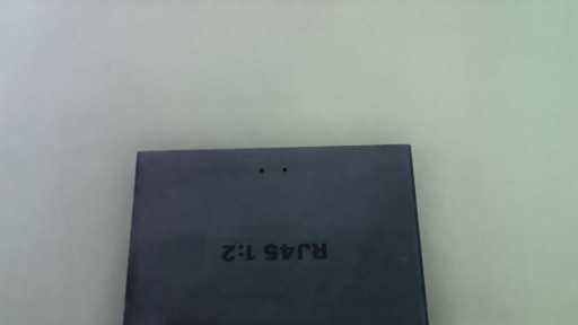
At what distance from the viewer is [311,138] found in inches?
6.41

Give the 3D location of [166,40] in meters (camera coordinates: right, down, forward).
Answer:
(-0.031, -0.031, 0.176)

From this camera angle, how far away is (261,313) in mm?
126

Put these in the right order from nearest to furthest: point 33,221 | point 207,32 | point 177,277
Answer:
1. point 177,277
2. point 33,221
3. point 207,32

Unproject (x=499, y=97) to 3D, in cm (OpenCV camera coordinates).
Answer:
(5.0, -1.6, 16.6)

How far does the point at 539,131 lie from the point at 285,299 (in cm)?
7.6

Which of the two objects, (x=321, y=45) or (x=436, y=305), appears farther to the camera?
(x=321, y=45)

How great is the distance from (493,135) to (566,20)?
3.9cm

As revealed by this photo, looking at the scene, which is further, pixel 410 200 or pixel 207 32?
pixel 207 32

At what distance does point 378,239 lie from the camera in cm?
13.2

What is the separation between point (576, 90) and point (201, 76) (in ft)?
0.297

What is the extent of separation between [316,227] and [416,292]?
22 mm

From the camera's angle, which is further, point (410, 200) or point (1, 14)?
point (1, 14)

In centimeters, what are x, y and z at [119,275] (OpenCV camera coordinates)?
(-3.7, 2.5, 15.0)

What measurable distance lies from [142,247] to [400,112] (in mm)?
69

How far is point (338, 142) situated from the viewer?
16.2 centimetres

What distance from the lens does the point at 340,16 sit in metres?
0.177

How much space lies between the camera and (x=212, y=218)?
0.441 feet

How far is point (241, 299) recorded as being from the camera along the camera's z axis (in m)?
0.128

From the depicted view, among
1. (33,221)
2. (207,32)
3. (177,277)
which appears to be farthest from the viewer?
(207,32)

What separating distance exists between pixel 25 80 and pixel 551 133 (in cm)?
12.7

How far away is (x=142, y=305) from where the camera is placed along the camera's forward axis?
5.03 inches

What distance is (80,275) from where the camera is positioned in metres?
0.150
